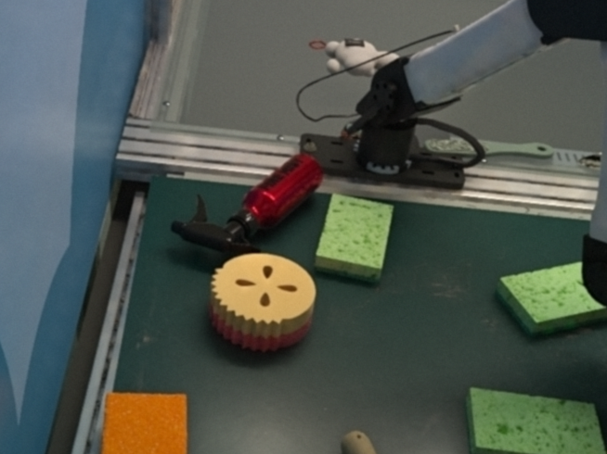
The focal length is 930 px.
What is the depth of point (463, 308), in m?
0.952
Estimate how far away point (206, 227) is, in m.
0.953
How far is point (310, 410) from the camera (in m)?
0.828
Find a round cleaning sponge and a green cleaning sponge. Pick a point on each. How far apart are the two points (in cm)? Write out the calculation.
Round cleaning sponge: pixel (263, 296), depth ≈ 88.0 cm
Green cleaning sponge: pixel (489, 417), depth ≈ 81.7 cm
Offset in the image plane ≈ 22.8 cm
Depth offset = 88.0 − 81.7 = 6.3 cm
Total distance = √(offset in the image plane² + depth offset²) = √(22.8² + 6.3²) = 23.7 cm
